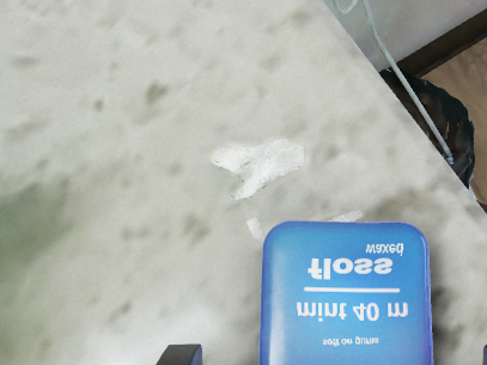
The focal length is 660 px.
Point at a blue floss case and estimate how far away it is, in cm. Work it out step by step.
Pixel: (346, 332)
Endpoints: (259, 333), (431, 333)
Apparent span = 431 - 259 = 172 px
Physical span ≈ 3.9 cm
Distance from the camera = focal length * physical span / apparent span = 660 * 3.9 / 172 = 15.0 cm
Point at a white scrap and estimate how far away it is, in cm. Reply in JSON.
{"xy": [253, 164], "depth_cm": 17.8}
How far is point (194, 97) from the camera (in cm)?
18.7
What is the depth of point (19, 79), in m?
0.189
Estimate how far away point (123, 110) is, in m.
0.185
